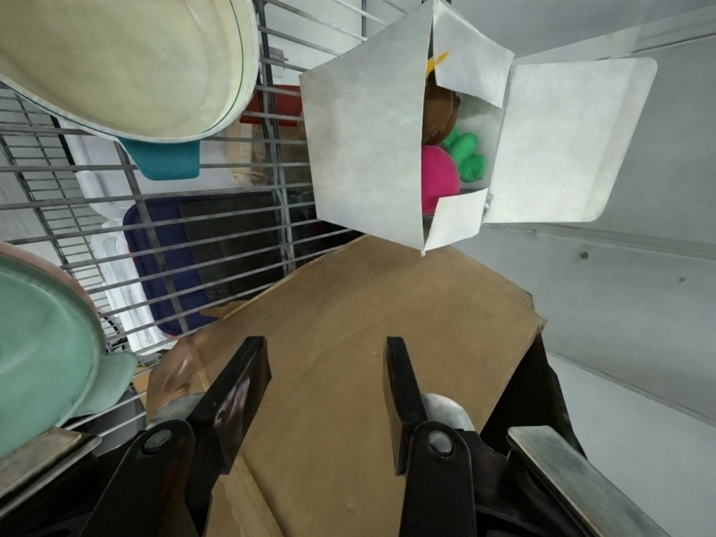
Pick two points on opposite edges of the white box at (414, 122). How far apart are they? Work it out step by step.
Real span ≈ 31.6 cm
Endpoints: (300, 91), (615, 179)
Span in pixels = √((615 - 300)² + (179 - 91)²) = 327 px
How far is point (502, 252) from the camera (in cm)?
91.2
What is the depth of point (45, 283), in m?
0.109
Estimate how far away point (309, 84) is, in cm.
21.5
